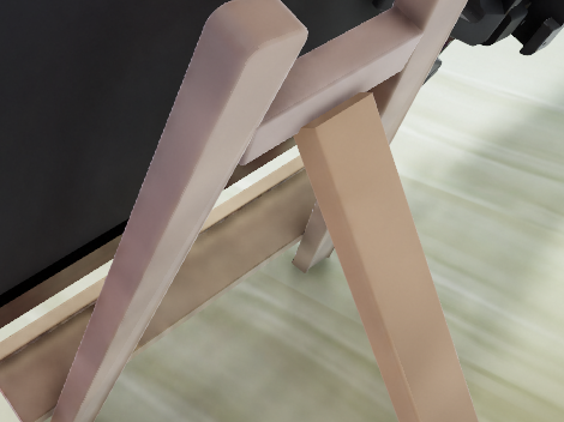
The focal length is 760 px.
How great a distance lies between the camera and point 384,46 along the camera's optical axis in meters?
0.19

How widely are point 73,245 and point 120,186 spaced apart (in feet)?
0.10

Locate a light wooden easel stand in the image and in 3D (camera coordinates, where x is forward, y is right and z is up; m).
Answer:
(348, 91), at (0.196, 0.017, 0.031)

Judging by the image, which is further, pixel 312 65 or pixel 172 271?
pixel 172 271

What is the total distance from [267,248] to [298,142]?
169mm

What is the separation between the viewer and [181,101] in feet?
0.52

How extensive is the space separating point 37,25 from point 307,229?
0.21 metres

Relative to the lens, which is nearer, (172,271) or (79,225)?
(172,271)

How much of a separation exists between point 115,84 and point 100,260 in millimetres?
105

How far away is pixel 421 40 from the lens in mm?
204

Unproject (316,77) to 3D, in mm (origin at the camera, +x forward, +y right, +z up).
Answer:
(182, 8, 33)

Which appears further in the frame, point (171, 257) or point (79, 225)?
point (79, 225)

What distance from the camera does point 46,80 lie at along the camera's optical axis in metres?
0.18

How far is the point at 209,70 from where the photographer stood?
5.78 inches

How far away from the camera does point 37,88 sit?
7.16 inches

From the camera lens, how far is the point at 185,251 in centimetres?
21.6

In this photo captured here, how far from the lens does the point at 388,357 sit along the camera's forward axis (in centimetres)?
21.9

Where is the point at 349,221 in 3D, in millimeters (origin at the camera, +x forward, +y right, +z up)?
(199, 18, -3)
